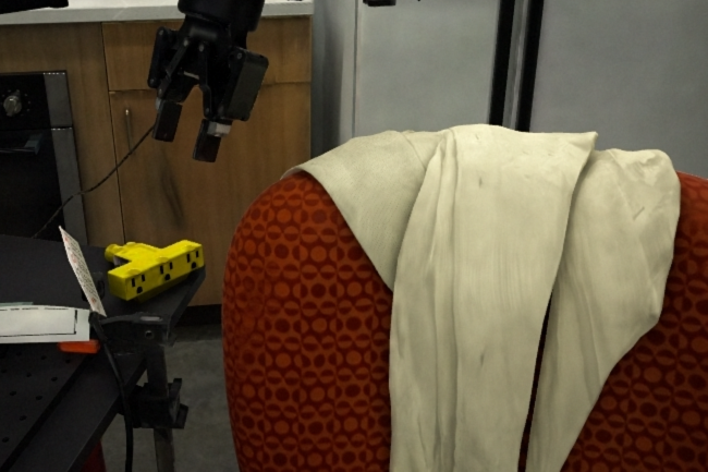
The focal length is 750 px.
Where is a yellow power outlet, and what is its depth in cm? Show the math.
Position in the image: (142, 281)
Edges: (107, 274), (194, 269)
Span in pixels = √((194 - 107)² + (274 - 269)²) = 87 px
True span ≈ 9.9 cm
Distance = focal length · true span / span in pixels = 750 · 9.9 / 87 = 85.3 cm
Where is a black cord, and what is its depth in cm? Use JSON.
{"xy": [126, 407], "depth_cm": 66.8}
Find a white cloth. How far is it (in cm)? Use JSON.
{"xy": [432, 202], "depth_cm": 59.4}
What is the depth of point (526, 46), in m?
1.525
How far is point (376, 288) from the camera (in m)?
0.618
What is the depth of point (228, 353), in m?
0.638
